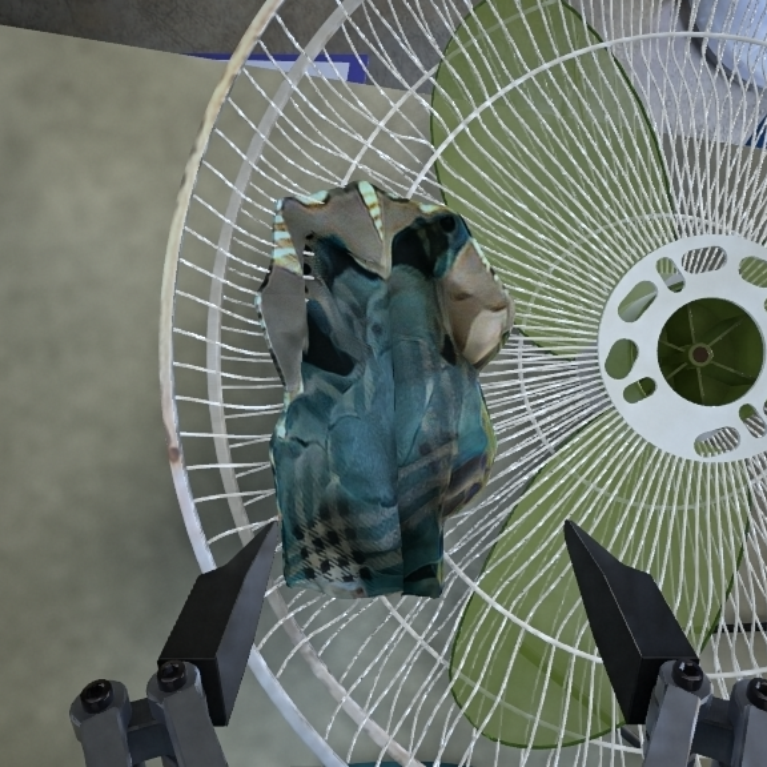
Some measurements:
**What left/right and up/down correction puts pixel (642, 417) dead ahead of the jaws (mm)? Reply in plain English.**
93 mm right and 5 mm up to line up with pixel (642, 417).

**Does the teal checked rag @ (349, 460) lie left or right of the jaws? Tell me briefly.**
Left, judging by the image.

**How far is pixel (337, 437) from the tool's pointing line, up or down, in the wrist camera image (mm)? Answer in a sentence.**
Move 4 mm up.

